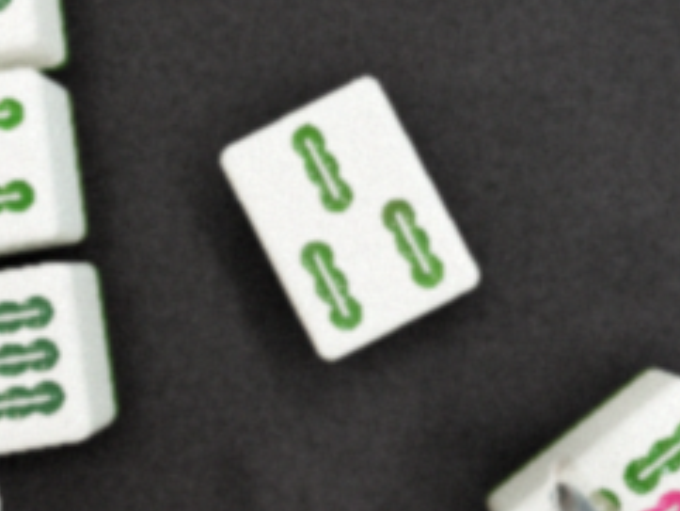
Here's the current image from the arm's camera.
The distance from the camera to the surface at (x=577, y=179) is one hundred eighty-five millimetres.
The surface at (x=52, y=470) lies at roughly one hundred eighty-seven millimetres from the camera.
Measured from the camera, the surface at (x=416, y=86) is one hundred eighty-six millimetres away.
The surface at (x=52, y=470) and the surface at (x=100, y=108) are seventy-five millimetres apart.
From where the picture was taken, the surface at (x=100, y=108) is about one hundred eighty-eight millimetres away.
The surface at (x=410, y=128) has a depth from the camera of one hundred eighty-six millimetres.
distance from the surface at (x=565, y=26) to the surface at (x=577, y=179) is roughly thirty-two millimetres
